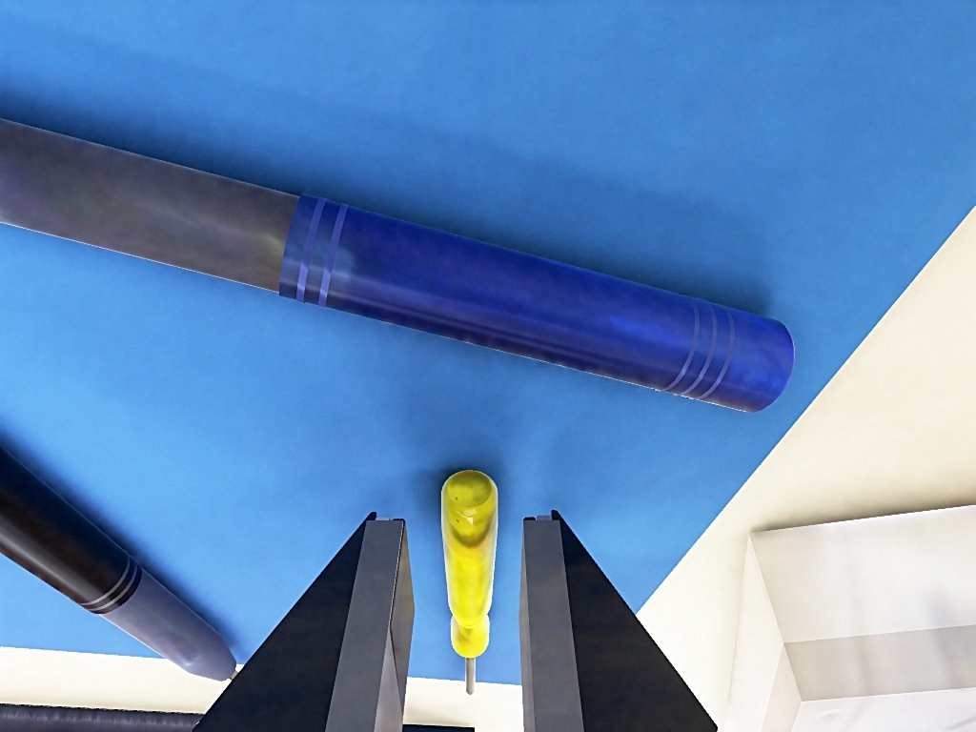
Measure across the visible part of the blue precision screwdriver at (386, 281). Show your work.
True size: about 1.2 cm
Endpoints: (377, 321), (402, 220)
Size in pixels = sqrt((402 - 377)^2 + (321 - 220)^2) = 104 px
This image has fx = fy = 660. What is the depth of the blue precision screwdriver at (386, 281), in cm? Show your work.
Distance = focal length * true size / size in pixels = 660 * 1.2 / 104 = 7.6 cm
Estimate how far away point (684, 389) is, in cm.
8.4
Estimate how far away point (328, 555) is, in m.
0.139
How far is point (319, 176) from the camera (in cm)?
7.7
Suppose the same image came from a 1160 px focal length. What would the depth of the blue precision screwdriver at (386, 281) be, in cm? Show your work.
Distance = focal length * true size / size in pixels = 1160 * 1.2 / 104 = 13.4 cm
